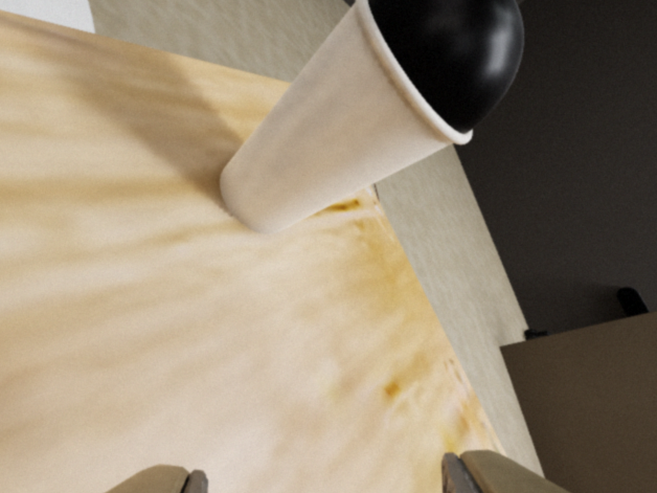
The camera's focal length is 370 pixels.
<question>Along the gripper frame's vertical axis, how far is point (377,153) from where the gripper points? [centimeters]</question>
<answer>Shift 11.8 cm up.</answer>
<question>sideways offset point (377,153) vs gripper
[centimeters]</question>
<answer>Probably 2.9 cm to the right.</answer>
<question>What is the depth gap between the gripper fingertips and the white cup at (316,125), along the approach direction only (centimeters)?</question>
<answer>6.8 cm ahead.</answer>
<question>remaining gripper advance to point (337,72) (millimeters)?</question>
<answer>Roughly 51 mm.</answer>
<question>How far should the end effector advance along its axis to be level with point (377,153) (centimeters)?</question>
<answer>6.8 cm more.</answer>
